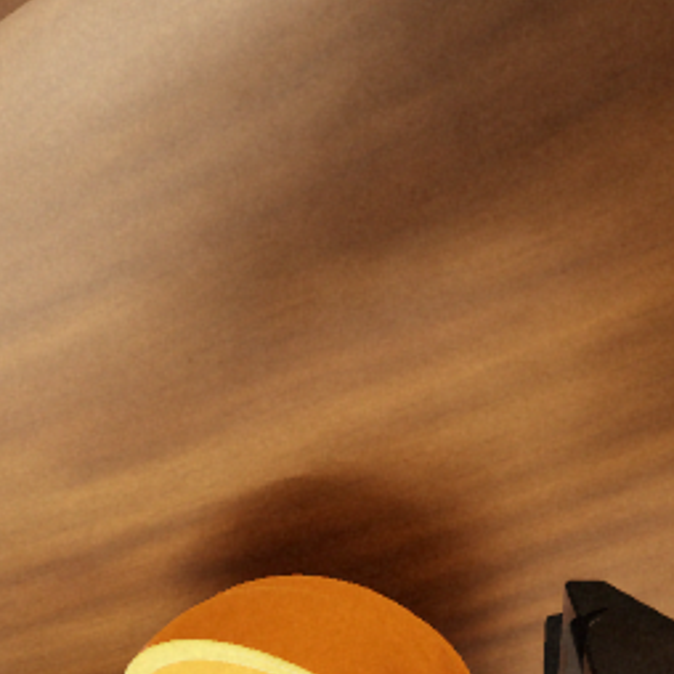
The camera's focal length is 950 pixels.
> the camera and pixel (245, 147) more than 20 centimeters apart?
nope
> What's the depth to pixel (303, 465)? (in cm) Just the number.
12.6
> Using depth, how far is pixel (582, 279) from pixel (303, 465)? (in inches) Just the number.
1.7
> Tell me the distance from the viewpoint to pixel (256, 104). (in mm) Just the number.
102
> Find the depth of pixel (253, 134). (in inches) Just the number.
4.1
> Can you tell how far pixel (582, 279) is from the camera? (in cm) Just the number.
10.8
